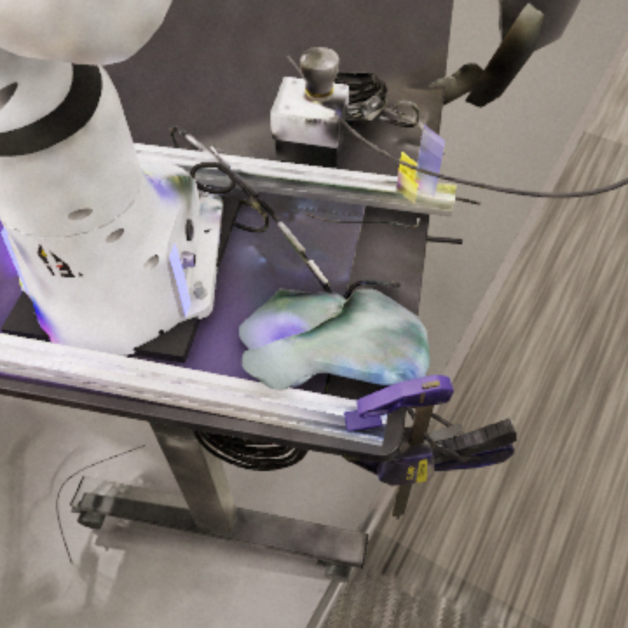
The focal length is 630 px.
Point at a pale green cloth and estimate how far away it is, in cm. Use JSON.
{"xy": [314, 335], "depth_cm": 53.9}
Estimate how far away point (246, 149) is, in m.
0.76
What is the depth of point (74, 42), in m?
0.30
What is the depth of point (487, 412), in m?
1.55
